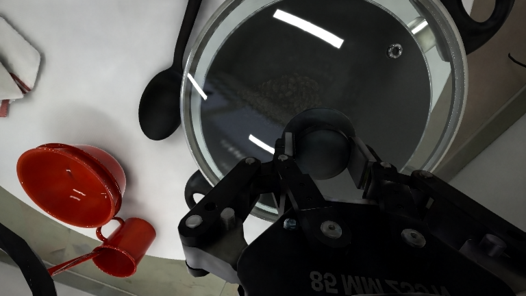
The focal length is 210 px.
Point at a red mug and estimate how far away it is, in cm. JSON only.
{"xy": [117, 260], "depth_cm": 44.1}
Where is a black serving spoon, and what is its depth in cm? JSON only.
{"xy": [158, 91], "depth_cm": 32.7}
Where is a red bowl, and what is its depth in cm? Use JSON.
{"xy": [101, 160], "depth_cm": 34.7}
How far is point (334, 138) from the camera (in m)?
0.145
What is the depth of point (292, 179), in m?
0.096
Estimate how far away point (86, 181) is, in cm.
40.3
